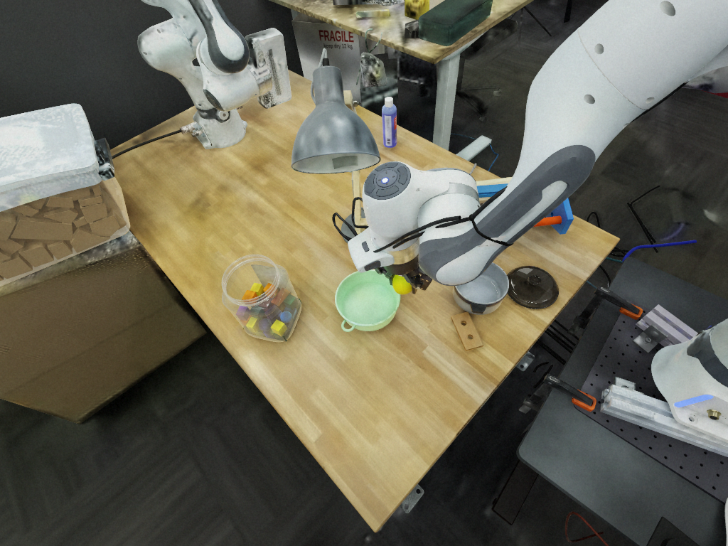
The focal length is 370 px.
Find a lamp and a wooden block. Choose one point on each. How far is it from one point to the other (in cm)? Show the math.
Lamp: pixel (329, 129), depth ≈ 57.6 cm
Wooden block: pixel (460, 328), depth ≈ 86.2 cm
Gap across the image ≈ 44.5 cm
Depth gap = 86.2 - 57.6 = 28.6 cm
Straight-line distance = √(gap across the image² + depth gap²) = √(44.5² + 28.6²) = 52.9 cm
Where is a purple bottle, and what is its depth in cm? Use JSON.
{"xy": [387, 135], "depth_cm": 122.6}
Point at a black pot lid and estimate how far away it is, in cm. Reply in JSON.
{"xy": [523, 287], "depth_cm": 89.7}
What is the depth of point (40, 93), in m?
1.629
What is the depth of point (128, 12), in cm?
168.6
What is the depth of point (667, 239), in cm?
186.3
